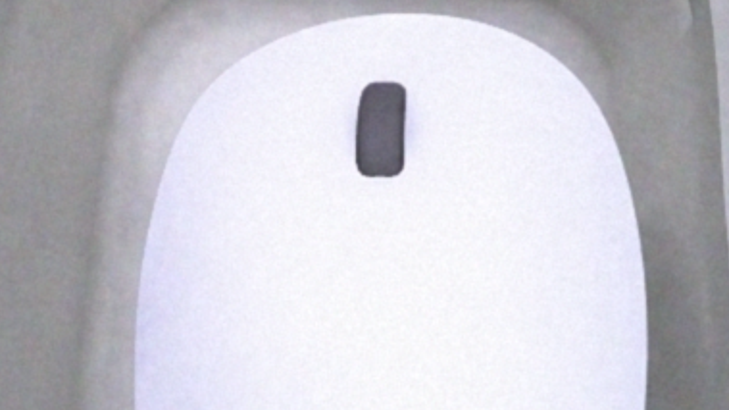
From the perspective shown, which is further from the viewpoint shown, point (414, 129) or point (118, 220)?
point (118, 220)

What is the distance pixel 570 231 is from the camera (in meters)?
0.102

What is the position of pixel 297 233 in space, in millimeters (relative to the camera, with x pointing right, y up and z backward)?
(-7, -3, -100)

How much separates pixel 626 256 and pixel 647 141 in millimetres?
54

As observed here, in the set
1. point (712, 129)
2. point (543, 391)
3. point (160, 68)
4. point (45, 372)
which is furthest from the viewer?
point (160, 68)

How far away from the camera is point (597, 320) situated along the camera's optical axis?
0.318ft

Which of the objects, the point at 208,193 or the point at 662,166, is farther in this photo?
the point at 662,166

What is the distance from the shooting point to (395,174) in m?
0.102

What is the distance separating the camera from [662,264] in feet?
0.468

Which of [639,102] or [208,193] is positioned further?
[639,102]

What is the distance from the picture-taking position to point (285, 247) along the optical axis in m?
0.099

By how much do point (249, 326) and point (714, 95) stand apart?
0.259 feet

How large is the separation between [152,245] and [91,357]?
61mm

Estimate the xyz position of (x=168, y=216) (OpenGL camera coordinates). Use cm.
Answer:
(-2.4, -0.1, -11.2)

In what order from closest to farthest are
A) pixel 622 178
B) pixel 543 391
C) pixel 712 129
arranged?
pixel 543 391 → pixel 622 178 → pixel 712 129

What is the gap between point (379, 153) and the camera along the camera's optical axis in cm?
10.3

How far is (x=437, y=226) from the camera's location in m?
0.098

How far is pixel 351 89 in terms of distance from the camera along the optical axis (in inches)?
4.45

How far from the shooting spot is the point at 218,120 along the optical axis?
4.62 inches

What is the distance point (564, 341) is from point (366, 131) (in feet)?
0.107

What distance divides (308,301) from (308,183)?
0.015 meters

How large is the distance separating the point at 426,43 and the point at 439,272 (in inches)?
1.48

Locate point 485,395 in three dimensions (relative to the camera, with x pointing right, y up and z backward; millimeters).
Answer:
(12, -19, -90)
